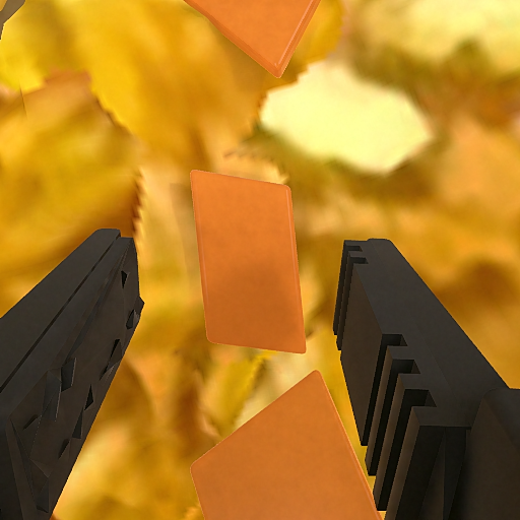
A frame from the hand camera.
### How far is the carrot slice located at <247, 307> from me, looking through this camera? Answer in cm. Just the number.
8.7

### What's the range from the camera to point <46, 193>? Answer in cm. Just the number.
8.3

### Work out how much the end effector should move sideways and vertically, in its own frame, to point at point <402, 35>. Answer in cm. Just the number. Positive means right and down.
[3.2, -3.6]

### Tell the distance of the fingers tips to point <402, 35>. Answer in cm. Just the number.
6.4

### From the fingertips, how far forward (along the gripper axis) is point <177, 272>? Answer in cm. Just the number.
1.8

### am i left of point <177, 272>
no

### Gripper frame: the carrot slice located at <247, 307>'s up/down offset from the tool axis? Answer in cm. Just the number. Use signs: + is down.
1.3

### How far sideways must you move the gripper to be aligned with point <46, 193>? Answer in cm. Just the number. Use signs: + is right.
-3.8

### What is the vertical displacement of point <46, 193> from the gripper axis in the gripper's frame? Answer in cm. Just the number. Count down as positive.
-0.9

